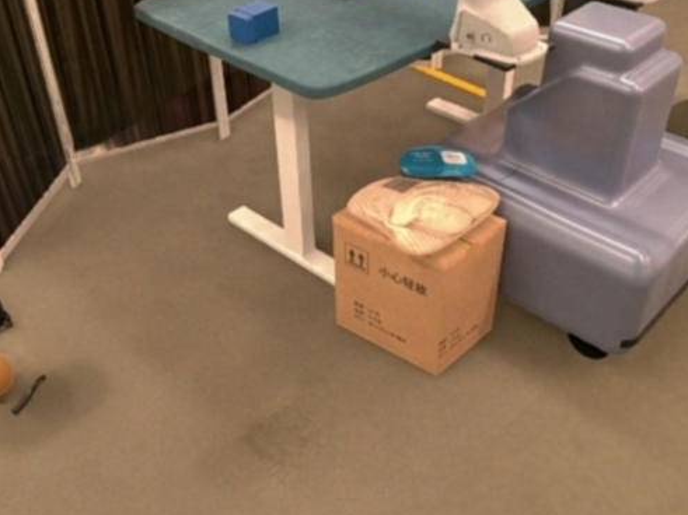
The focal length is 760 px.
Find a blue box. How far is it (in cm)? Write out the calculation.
Pixel: (241, 24)
Opposite edges: (228, 25), (278, 18)
Size in pixels = sqrt((278 - 228)^2 + (25 - 18)^2) = 50 px
True size: about 11.5 cm
Depth = focal length * true size / size in pixels = 760 * 11.5 / 50 = 174.8 cm
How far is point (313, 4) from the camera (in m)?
1.914
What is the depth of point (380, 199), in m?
1.796
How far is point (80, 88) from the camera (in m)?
2.464
